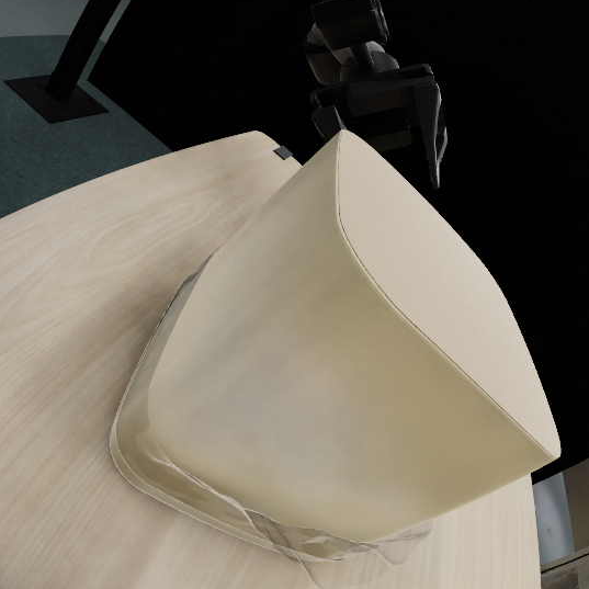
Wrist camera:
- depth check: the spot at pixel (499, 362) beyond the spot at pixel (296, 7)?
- No.
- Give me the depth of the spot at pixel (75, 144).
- Around 1.28 m.
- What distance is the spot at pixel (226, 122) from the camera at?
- Around 1.55 m.
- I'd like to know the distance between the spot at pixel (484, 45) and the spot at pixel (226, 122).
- Around 0.98 m.
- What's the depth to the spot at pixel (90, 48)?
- Around 1.28 m.
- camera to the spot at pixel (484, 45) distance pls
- Around 1.15 m.
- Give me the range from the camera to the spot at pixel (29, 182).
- Around 1.04 m.
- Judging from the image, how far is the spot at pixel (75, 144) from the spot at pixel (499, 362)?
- Around 1.53 m.
